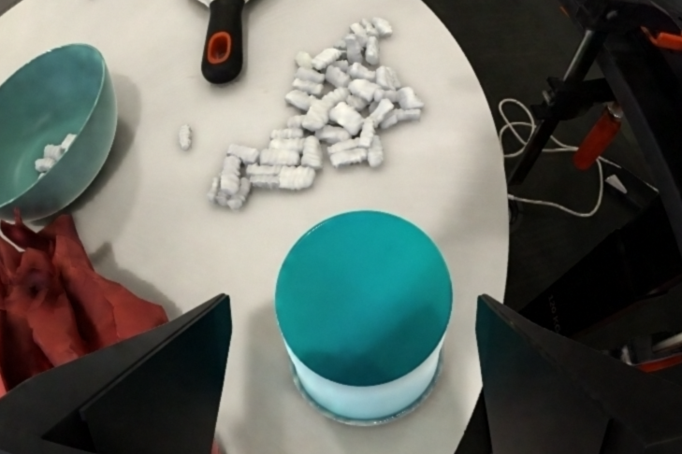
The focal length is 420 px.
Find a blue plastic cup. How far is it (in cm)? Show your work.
Location: (370, 263)
Endpoints: (276, 318), (449, 318)
Apparent size = 449 − 276 = 173 px
True size ≈ 5.8 cm
Distance = focal length × true size ÷ apparent size = 420 × 5.8 ÷ 173 = 14.1 cm
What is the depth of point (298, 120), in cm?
30.6
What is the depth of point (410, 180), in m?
0.295
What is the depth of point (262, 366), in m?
0.247
